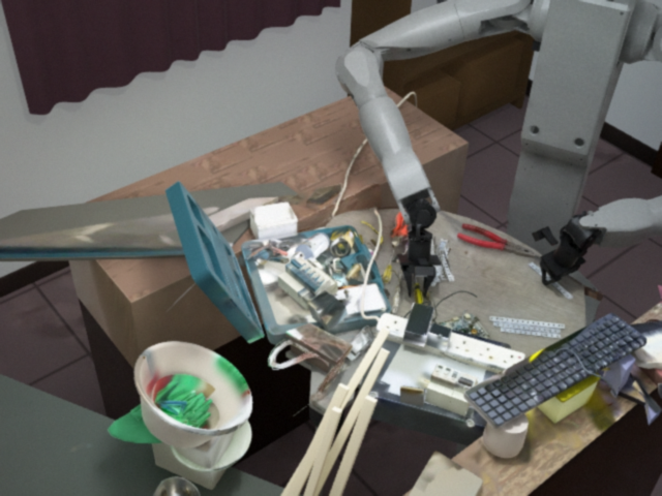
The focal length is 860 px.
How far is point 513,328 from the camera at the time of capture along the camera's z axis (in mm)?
2141

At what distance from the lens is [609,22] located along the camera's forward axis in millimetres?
2003

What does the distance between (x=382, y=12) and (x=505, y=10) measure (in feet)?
5.22

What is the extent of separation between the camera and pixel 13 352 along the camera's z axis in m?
3.25

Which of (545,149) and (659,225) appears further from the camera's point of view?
(545,149)

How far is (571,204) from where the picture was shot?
2435 mm

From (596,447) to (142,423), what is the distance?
1004 millimetres

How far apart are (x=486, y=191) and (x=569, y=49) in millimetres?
1984

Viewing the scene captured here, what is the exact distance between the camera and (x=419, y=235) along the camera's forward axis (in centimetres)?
209.7

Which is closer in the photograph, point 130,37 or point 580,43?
point 580,43

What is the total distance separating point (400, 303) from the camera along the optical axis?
7.217ft

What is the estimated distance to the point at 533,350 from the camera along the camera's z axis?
2.09 meters

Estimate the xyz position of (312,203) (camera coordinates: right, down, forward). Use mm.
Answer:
(-51, -127, 2432)

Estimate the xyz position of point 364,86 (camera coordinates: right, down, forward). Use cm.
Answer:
(8.5, -41.2, 218.6)

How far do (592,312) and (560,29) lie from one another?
1245 millimetres

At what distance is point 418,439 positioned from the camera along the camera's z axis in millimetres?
3016
